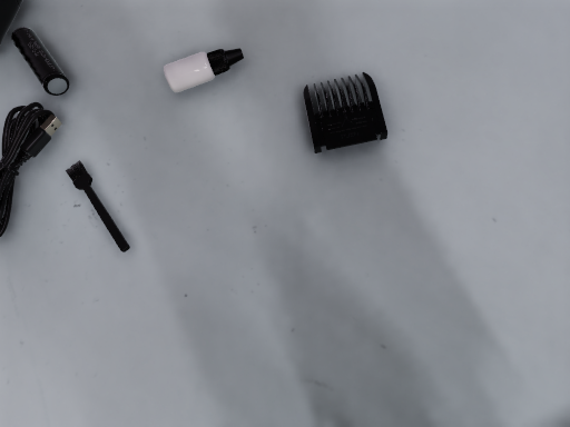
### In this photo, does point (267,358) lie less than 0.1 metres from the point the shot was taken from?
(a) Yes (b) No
(b) No

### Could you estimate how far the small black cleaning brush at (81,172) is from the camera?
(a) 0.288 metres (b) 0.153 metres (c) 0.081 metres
(a) 0.288 metres

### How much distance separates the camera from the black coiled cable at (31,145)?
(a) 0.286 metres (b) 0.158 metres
(a) 0.286 metres

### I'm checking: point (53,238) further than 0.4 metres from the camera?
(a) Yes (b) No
(b) No

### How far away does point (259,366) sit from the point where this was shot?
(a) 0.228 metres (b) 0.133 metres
(a) 0.228 metres

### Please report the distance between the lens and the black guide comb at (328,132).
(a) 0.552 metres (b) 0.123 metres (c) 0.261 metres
(c) 0.261 metres

